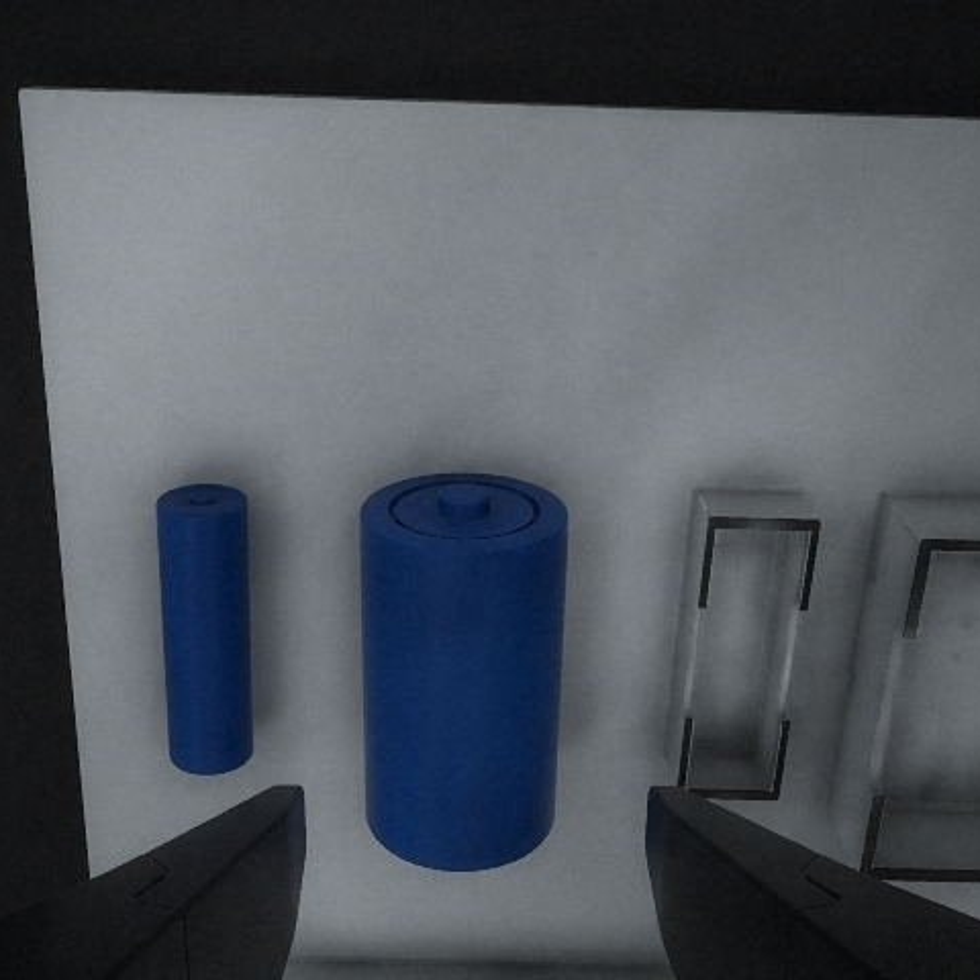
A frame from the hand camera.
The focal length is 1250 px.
What advance is still needed to bring the fingertips level with the thin blue cylinder at [207, 521]? In centimeters, please. No need to be exact. 4 cm
How far ahead of your fingertips is the spot at [466, 344], counting only the way the gripper faces? In centimeters, please. No need to be exact. 6 cm
fingertips to the spot at [952, 509], full move in tool frame pls
In centimeters, please. No need to be exact. right: 8 cm / up: 2 cm / forward: 5 cm
how much do we shift the wrist sideways to center the fingers on the thin blue cylinder at [207, 521]
In centimeters, please. No need to be exact. left: 4 cm
